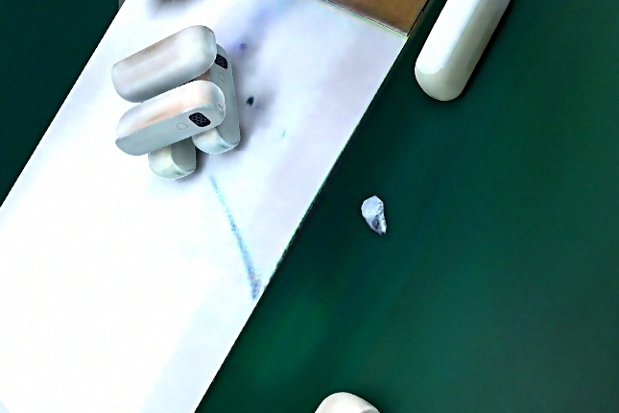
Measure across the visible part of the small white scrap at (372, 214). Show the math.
Actual span ≈ 2.9 cm
Opposite edges: (370, 197), (376, 233)
Apparent span = √((376 − 370)² + (233 − 197)²) = 36 px
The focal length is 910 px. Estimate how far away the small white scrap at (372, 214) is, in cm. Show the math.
Depth = focal length × actual span / apparent span = 910 × 2.9 / 36 = 73.3 cm
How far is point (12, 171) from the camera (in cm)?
225.7
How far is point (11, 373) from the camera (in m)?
0.86
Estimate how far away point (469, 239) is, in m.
0.65
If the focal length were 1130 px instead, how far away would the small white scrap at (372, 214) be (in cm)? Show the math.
Depth = focal length × actual span / apparent span = 1130 × 2.9 / 36 = 91.0 cm
